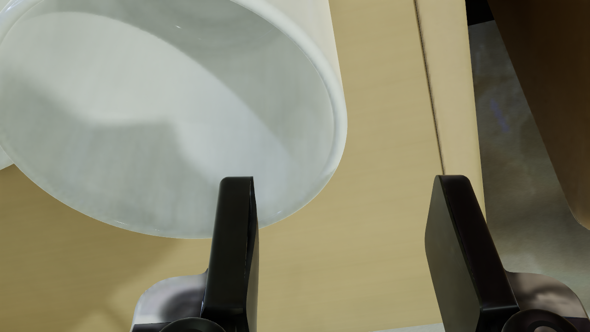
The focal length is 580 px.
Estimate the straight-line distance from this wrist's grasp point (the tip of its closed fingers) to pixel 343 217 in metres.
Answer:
0.211

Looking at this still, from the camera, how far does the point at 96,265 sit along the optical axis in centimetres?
38.0

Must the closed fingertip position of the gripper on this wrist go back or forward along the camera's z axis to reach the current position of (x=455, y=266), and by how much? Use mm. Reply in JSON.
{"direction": "back", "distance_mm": 23}

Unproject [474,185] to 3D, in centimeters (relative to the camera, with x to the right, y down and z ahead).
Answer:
(9.6, 1.0, 31.2)

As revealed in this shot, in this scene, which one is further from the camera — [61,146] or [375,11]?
[375,11]

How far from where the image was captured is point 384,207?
33.1 centimetres

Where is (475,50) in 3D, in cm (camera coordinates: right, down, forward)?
(28.0, -17.8, 90.2)

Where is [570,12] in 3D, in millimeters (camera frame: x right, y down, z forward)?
(166, -92, 350)

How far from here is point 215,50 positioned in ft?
0.774

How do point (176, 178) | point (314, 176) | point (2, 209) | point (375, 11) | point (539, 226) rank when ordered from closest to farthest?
point (314, 176)
point (176, 178)
point (375, 11)
point (2, 209)
point (539, 226)

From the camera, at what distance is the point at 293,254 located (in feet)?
1.203

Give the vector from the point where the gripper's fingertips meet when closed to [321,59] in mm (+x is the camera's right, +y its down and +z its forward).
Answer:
(-5, -32, 2)

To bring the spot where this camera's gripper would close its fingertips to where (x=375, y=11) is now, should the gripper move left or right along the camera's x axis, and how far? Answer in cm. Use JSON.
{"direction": "right", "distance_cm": 2.2}

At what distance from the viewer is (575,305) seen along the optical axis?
0.317ft

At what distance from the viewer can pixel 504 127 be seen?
78.3 centimetres

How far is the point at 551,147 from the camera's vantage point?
0.477 meters

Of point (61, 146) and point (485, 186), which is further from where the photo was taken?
point (485, 186)

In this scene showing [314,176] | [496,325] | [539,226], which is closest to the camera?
[496,325]

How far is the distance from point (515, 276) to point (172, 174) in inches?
4.90

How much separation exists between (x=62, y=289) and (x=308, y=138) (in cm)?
29.4

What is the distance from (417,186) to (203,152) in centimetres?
15.2

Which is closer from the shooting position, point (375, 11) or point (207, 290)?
point (207, 290)

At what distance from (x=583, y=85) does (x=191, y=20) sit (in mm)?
247

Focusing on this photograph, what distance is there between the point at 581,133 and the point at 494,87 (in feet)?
1.580

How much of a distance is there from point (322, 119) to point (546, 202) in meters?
0.598

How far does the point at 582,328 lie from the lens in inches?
3.66

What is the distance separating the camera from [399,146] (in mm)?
296
